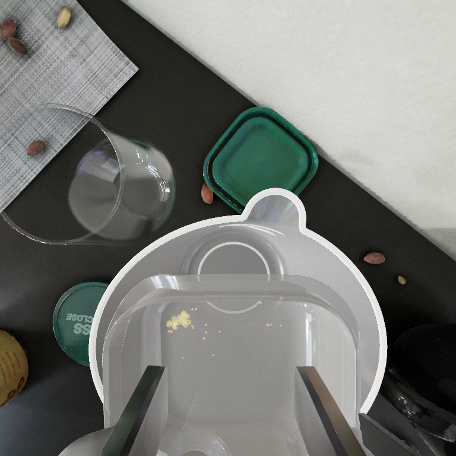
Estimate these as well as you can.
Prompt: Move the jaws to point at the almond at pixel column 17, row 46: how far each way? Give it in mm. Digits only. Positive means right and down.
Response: -188, -218

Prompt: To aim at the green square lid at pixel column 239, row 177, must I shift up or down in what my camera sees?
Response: up

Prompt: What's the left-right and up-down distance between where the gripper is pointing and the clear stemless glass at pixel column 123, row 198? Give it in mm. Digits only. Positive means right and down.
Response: -54, -77

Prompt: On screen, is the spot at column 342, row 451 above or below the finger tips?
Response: below

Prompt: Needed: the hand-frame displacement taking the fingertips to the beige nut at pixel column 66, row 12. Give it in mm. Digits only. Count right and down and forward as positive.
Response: -144, -246, 123

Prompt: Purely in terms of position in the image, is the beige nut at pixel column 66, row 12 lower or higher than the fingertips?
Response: higher

